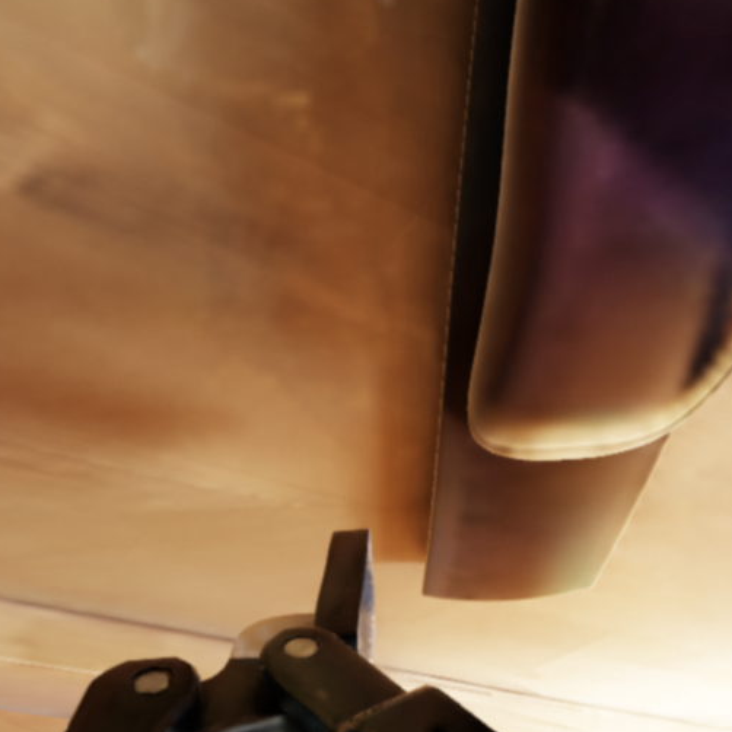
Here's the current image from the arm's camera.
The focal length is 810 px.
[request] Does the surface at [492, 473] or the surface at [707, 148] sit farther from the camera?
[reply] The surface at [492, 473] lies farther out.
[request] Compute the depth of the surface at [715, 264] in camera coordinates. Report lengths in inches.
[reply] The camera is 3.7 in from the surface at [715, 264].
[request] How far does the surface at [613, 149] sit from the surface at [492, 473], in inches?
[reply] Roughly 3.5 in.
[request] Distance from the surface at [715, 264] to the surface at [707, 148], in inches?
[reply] About 0.8 in apart.
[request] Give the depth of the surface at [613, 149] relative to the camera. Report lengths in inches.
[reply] The surface at [613, 149] sits about 3.2 in away.
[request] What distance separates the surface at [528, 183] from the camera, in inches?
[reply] The depth is 3.5 in.
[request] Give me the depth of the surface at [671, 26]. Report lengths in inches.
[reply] About 2.7 in.
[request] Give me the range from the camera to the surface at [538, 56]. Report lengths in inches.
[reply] Roughly 3.0 in.
